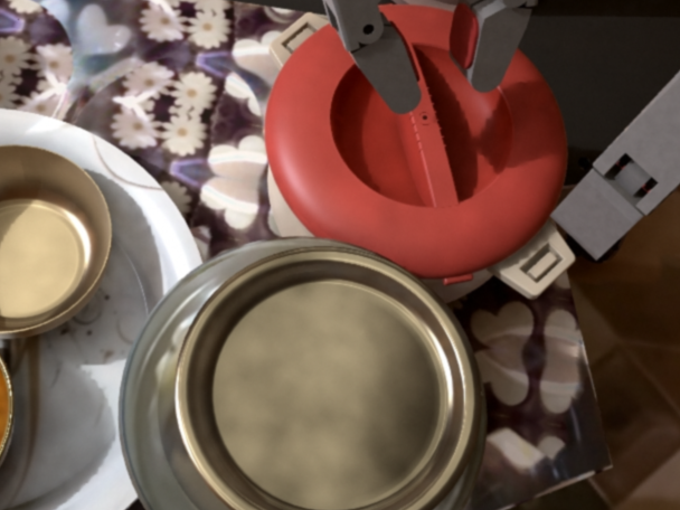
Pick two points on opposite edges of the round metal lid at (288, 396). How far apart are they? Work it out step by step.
Physical size ~ 15.0 cm
Opposite edges: (174, 396), (482, 396)
Size in the image = 482 - 174 = 308 px
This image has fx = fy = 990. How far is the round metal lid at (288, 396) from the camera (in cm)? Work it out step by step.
Depth = focal length * physical size / size in the image = 990 * 15.0 / 308 = 48.2 cm
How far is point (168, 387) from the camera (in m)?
0.51
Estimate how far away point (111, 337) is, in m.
0.63
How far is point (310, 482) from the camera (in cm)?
47.0
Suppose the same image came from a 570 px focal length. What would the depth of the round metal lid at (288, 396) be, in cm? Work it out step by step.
Depth = focal length * physical size / size in the image = 570 * 15.0 / 308 = 27.8 cm
